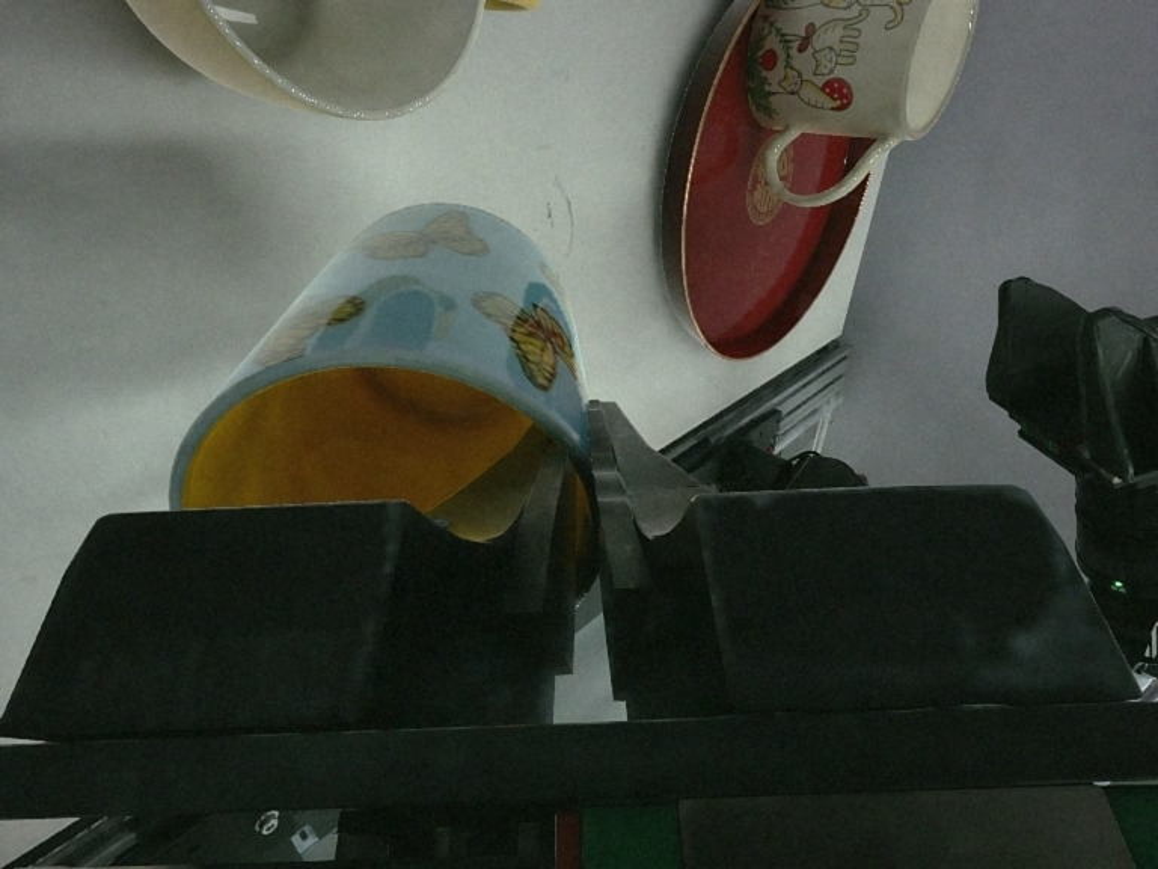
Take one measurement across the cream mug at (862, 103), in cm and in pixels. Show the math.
Real span ≈ 13.4 cm
Endpoints: (747, 103), (946, 103)
Span in pixels = 946 − 747 = 199 px
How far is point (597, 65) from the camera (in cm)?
32.9
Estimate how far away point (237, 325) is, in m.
0.251
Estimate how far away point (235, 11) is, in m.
0.200
